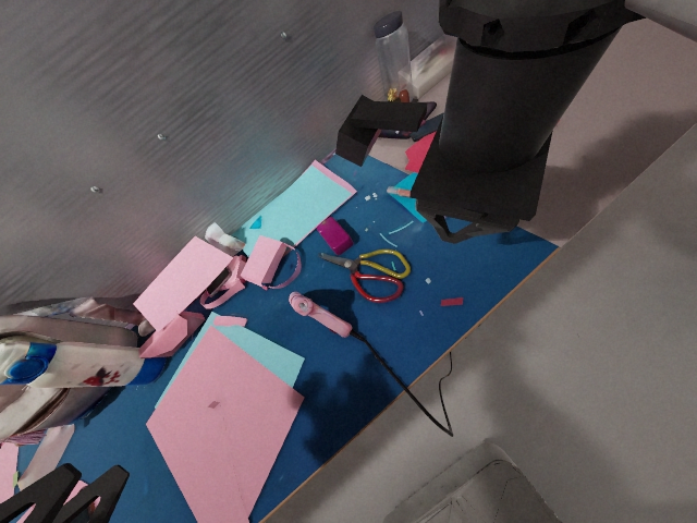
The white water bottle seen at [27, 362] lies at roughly 32cm from the camera.
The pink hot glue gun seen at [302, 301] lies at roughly 31cm from the camera.
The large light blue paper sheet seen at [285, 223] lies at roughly 55cm from the camera.
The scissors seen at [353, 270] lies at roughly 40cm from the camera.
